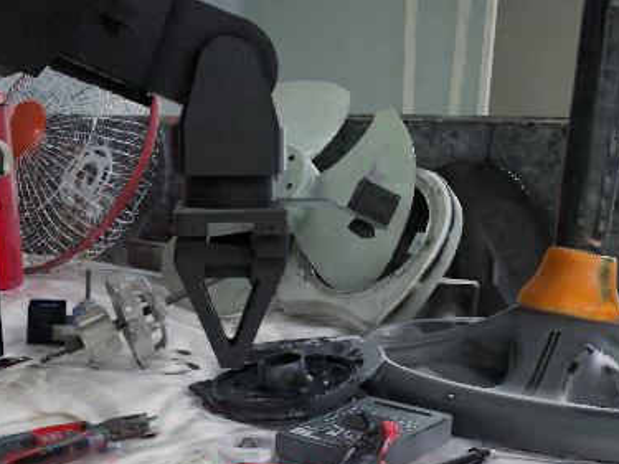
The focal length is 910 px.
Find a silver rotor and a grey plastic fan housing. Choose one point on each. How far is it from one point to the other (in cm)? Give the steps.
Silver rotor: pixel (144, 349), depth ~ 78.6 cm
Grey plastic fan housing: pixel (306, 288), depth ~ 107.1 cm
Difference across the image ~ 16.0 cm
Depth difference = 107.1 - 78.6 = 28.5 cm
Total distance = sqrt(difference across the image**2 + depth difference**2) = sqrt(16.0**2 + 28.5**2) = 32.7 cm
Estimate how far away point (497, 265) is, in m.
1.053
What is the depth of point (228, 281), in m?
1.074
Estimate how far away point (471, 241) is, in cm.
106.4
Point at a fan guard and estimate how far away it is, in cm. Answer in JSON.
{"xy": [122, 200], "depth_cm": 120.8}
